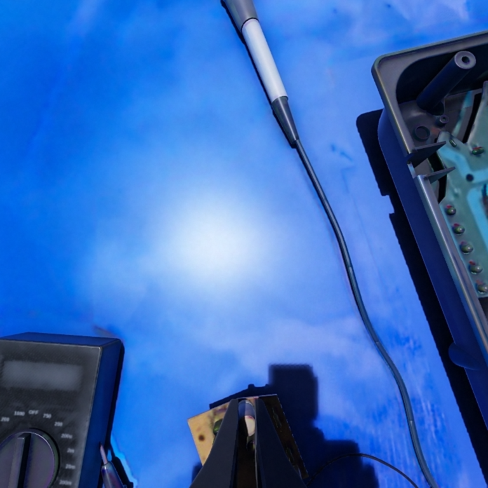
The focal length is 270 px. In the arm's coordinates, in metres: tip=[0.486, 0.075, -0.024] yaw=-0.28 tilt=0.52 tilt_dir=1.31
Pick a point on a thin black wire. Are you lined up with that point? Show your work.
Thin black wire: at (391, 466)
Going straight down, the gripper lands at: (246, 372)
Offset right in the picture ≈ 0.084 m
Offset up in the picture ≈ -0.051 m
Picture right, in the arm's axes = (cos(yaw), sin(yaw)) = (cos(-0.28), sin(-0.28)) = (0.961, -0.276)
Picture up, in the arm's axes = (-sin(yaw), cos(yaw)) = (0.276, 0.961)
Move = offset right × picture right + offset up × picture up = 0.084 × (0.961, -0.276) + (-0.051) × (0.276, 0.961) = (0.067, -0.072) m
New position = tip + move = (0.486, 0.075) + (0.067, -0.072) = (0.553, 0.003) m
Length of the move = √(0.067² + (-0.072)²) = 0.098 m
Lined up (within 0.02 m)? 0.098 ≥ 0.02, so no
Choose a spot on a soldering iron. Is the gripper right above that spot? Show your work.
Soldering iron: at (268, 70)
Going straight down, the gripper lands at: (246, 372)
Offset right in the picture ≈ 0.016 m
Offset up in the picture ≈ 0.204 m
Picture right, in the arm's axes = (cos(yaw), sin(yaw)) = (cos(-0.28), sin(-0.28)) = (0.961, -0.276)
Picture up, in the arm's axes = (-sin(yaw), cos(yaw)) = (0.276, 0.961)
Move = offset right × picture right + offset up × picture up = 0.016 × (0.961, -0.276) + 0.204 × (0.276, 0.961) = (0.072, 0.192) m
New position = tip + move = (0.486, 0.075) + (0.072, 0.192) = (0.558, 0.267) m
Length of the move = √(0.072² + 0.192²) = 0.205 m
Lined up (within 0.02 m)? 0.205 ≥ 0.02, so no
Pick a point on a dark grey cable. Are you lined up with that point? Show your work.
Dark grey cable: at (366, 321)
Going straight down, the gripper lands at: (246, 372)
Offset right in the picture ≈ 0.075 m
Offset up in the picture ≈ 0.031 m
Picture right, in the arm's axes = (cos(yaw), sin(yaw)) = (cos(-0.28), sin(-0.28)) = (0.961, -0.276)
Picture up, in the arm's axes = (-sin(yaw), cos(yaw)) = (0.276, 0.961)
Move = offset right × picture right + offset up × picture up = 0.075 × (0.961, -0.276) + 0.031 × (0.276, 0.961) = (0.081, 0.009) m
New position = tip + move = (0.486, 0.075) + (0.081, 0.009) = (0.567, 0.084) m
Length of the move = √(0.081² + 0.009²) = 0.081 m
Lined up (within 0.02 m)? 0.081 ≥ 0.02, so no
